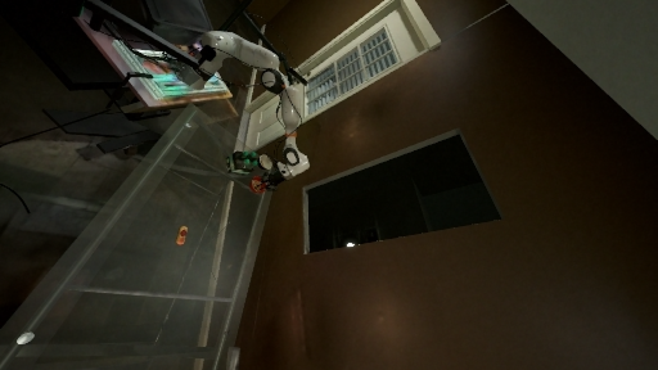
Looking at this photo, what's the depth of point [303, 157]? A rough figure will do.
about 46 inches
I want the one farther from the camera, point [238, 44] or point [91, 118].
point [91, 118]
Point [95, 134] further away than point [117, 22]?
yes
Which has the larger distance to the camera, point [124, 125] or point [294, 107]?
point [124, 125]
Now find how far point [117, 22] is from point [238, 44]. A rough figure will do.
about 22 inches
